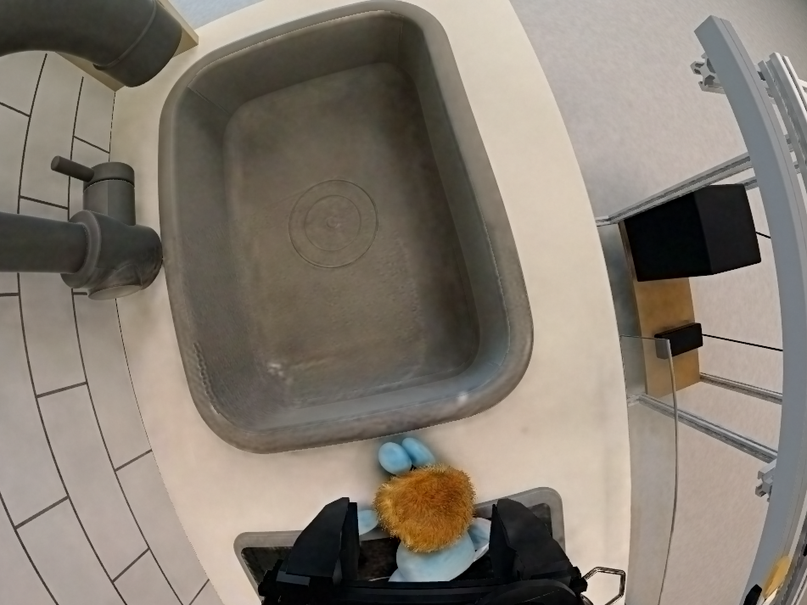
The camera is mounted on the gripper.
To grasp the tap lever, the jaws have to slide left.
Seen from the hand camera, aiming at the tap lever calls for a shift up.
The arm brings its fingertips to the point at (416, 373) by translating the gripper 0 inches left, 2 inches up and 4 inches forward.
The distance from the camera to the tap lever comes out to 6 inches.
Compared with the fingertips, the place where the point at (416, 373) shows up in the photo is higher.
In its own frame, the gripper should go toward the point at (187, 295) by 5 inches left and 4 inches up.
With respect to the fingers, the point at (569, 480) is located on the right.
